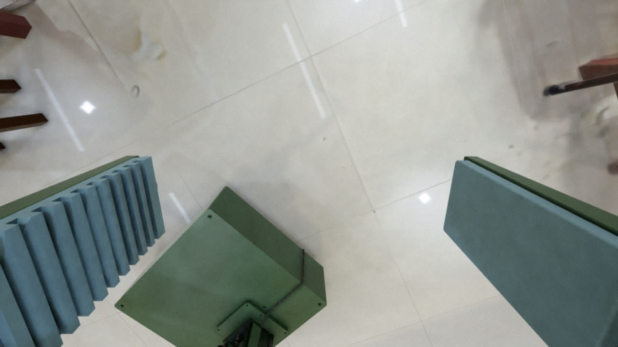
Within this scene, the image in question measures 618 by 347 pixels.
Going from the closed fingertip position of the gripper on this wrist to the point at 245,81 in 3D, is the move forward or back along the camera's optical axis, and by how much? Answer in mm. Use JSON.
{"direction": "forward", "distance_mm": 854}

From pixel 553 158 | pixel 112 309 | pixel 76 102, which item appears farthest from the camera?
pixel 112 309

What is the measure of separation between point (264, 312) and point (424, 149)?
80.2 cm

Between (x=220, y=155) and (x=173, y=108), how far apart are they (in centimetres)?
22.4

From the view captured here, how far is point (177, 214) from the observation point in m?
1.09

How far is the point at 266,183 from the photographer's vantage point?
105.6cm

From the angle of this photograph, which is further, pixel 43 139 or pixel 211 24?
pixel 43 139

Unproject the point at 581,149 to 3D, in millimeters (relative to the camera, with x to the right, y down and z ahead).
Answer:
(997, -89, 1021)

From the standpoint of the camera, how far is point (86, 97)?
3.113 ft

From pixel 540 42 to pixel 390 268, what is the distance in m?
0.97

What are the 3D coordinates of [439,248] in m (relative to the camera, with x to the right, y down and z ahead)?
(0.539, 0.311, 1.154)

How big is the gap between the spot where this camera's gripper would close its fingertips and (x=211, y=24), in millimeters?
980

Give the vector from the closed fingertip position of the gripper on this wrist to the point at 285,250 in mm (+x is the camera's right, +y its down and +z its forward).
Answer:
(-81, 266, 900)

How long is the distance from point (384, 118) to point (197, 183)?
73.0 cm

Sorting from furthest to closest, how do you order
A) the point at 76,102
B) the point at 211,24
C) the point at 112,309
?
the point at 112,309, the point at 76,102, the point at 211,24

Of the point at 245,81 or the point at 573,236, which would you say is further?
the point at 245,81

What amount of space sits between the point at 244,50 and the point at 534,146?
1.08 m

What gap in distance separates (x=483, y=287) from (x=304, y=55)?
1.22 m

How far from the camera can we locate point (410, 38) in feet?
2.94

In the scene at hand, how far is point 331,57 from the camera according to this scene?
914 millimetres

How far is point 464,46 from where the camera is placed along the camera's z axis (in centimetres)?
90.6

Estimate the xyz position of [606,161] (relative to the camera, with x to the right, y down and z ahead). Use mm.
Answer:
(1106, -44, 1037)

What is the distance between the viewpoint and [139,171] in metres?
0.07

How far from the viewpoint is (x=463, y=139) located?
1.01m

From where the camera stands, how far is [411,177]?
3.449 feet

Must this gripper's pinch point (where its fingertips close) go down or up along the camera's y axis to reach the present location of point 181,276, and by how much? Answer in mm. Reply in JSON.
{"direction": "down", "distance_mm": 327}
